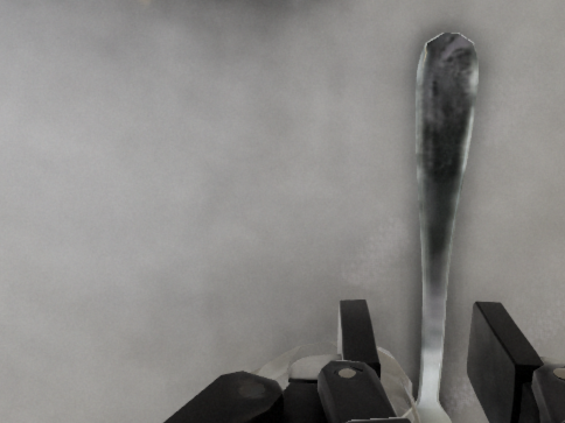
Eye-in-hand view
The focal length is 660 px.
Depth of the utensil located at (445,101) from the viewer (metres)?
0.191 meters
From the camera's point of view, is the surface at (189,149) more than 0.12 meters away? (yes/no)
Yes
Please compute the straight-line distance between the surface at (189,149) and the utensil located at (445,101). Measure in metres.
0.078 meters
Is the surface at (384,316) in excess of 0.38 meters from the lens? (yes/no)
No
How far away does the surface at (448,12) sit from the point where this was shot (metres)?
0.188 meters
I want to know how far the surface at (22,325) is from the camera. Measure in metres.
0.221 meters
